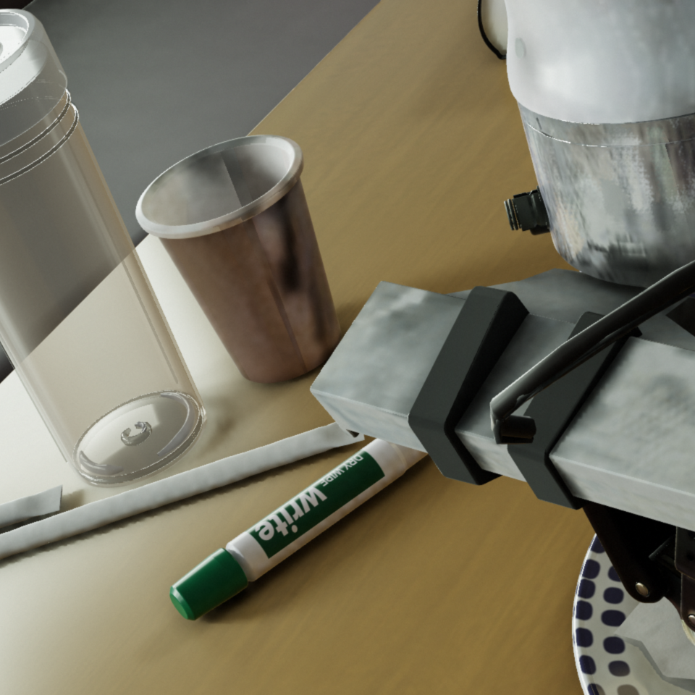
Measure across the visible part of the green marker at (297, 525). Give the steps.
Physical size: about 1.8 cm
Opposite edges: (282, 504), (309, 541)
Apparent size = sqrt((309 - 282)^2 + (541 - 504)^2) = 46 px
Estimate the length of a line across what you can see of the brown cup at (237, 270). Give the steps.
Physical size: about 10.7 cm
Opposite edges: (211, 146), (262, 382)
Apparent size = sqrt((262 - 211)^2 + (382 - 146)^2) = 241 px
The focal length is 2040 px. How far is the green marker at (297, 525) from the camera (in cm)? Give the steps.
Distance from the camera = focal length * physical size / apparent size = 2040 * 1.8 / 46 = 79.8 cm
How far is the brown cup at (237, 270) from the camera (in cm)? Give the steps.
Distance from the camera = focal length * physical size / apparent size = 2040 * 10.7 / 241 = 90.6 cm
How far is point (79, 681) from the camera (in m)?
0.781
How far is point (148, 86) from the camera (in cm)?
202.2
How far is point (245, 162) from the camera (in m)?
0.907
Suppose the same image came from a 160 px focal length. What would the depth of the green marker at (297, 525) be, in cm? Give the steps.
Distance from the camera = focal length * physical size / apparent size = 160 * 1.8 / 46 = 6.3 cm
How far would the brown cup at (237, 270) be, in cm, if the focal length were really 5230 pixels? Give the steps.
Distance from the camera = focal length * physical size / apparent size = 5230 * 10.7 / 241 = 232.2 cm
